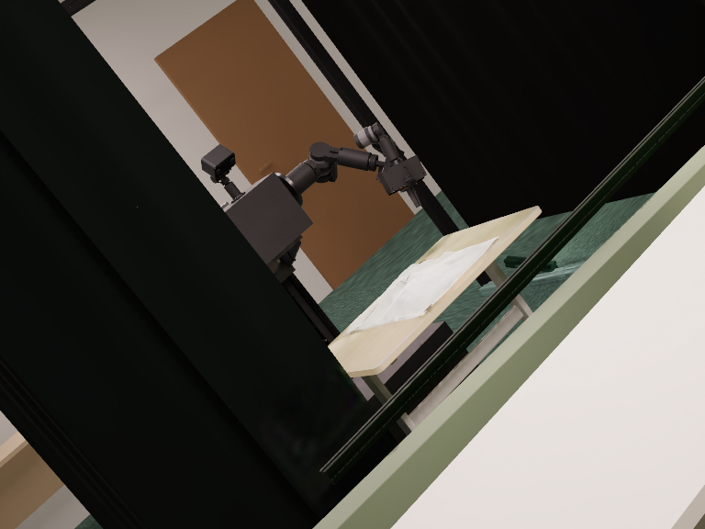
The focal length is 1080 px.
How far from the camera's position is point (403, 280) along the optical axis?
3559 millimetres

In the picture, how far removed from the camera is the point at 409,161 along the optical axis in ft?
12.865

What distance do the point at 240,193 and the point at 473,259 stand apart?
3.585 feet

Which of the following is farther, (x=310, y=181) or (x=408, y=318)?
(x=310, y=181)

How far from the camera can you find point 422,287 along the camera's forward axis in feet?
11.062

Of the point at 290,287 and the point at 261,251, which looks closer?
the point at 261,251

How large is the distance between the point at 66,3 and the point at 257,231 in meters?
1.392

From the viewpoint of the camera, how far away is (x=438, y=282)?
3341mm

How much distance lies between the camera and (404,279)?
3.558 metres

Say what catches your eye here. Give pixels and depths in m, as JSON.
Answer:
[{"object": "white cloth", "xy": [395, 299], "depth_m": 3.487}]

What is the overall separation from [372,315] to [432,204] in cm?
171.4

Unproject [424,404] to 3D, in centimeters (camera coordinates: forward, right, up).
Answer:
(346.3, 23.0, -44.7)

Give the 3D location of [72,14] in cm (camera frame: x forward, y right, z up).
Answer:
(456.3, -117.9, 105.2)

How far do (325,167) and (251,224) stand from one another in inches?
17.11

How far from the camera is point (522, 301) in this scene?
3.667 m

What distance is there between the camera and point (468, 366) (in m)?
3.557

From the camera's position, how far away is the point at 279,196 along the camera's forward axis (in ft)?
13.366

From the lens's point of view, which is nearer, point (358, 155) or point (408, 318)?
point (408, 318)
